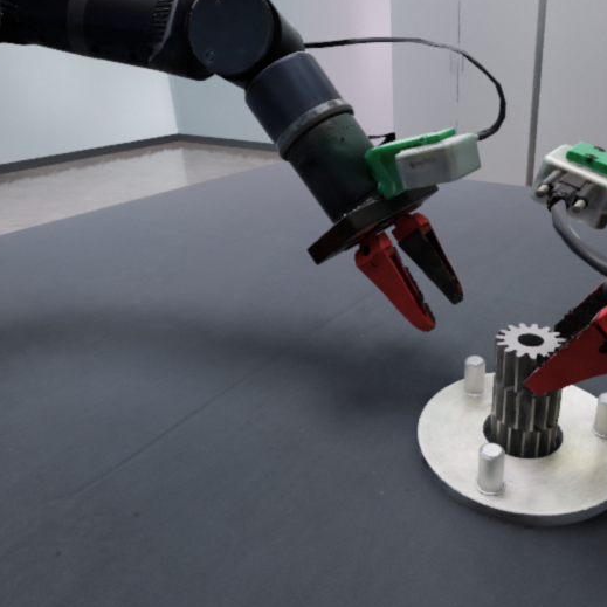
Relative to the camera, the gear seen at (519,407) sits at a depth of 308 mm.
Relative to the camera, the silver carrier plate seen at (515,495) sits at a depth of 295 mm.
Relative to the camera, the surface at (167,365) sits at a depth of 484 mm.
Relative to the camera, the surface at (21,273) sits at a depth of 712 mm.
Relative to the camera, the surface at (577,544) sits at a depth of 269 mm.
